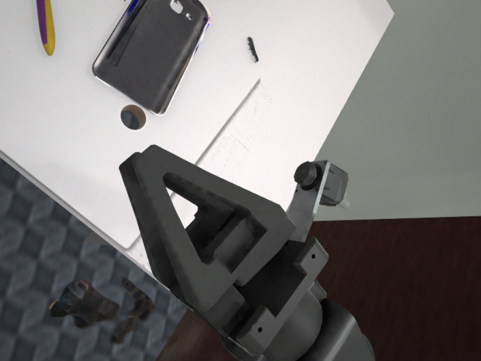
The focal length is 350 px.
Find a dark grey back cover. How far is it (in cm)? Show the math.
Position in the image: (166, 44)
Opposite edges: (119, 21), (189, 64)
Span in the image = sqrt((189 - 119)^2 + (64 - 21)^2) = 82 px
Real span ≈ 7.3 cm
Depth = focal length * real span / span in the image = 350 * 7.3 / 82 = 31.2 cm
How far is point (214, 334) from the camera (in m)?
0.917
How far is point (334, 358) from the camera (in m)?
0.199
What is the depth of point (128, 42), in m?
0.309
